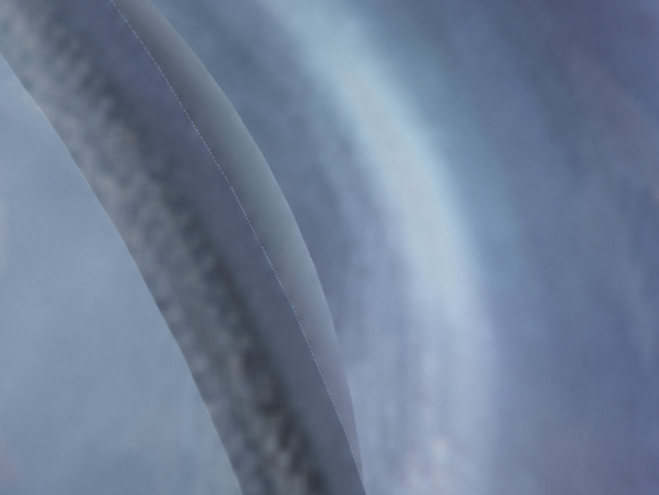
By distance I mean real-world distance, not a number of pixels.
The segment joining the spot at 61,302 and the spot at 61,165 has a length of 24 mm.
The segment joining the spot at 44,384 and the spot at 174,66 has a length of 101 mm.
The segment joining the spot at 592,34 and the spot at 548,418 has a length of 75 mm.
